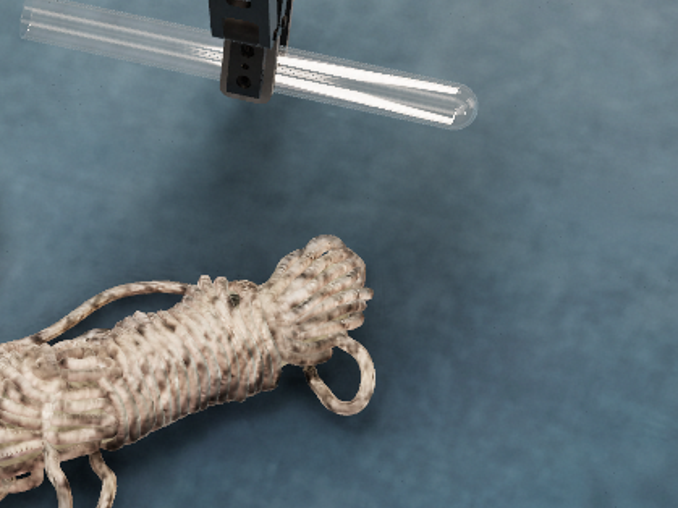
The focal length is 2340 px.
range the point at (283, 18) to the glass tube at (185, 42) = 5 cm
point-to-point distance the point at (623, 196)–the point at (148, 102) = 21 cm
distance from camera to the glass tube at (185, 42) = 98 cm
